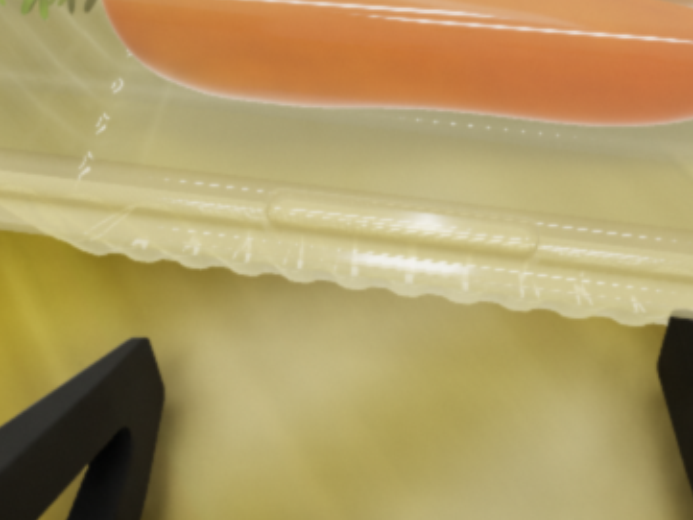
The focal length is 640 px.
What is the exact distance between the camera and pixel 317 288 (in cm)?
13.4

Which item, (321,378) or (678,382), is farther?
(321,378)

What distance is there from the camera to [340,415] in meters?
0.124

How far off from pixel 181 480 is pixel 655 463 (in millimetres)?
87

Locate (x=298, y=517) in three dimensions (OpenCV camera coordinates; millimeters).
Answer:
(-8, 46, 118)

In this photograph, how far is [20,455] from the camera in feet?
0.252

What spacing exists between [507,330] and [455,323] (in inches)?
0.41

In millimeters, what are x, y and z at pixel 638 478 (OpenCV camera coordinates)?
(53, 40, 116)

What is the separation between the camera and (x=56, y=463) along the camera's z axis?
3.31 inches

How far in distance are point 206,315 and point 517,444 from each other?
0.066 metres

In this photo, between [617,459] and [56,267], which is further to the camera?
[56,267]

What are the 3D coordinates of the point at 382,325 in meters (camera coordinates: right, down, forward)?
(0.008, 0.013, 0.130)

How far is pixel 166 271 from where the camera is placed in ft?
0.454

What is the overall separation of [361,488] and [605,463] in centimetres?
4.5

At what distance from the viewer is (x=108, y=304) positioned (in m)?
0.137

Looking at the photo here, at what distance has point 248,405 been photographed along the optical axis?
12.6 centimetres

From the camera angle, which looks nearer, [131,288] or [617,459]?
[617,459]

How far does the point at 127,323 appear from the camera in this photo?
135 mm

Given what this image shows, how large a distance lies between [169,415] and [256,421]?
1.7 cm

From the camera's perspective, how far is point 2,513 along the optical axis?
7.4 cm

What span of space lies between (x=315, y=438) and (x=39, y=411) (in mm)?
52
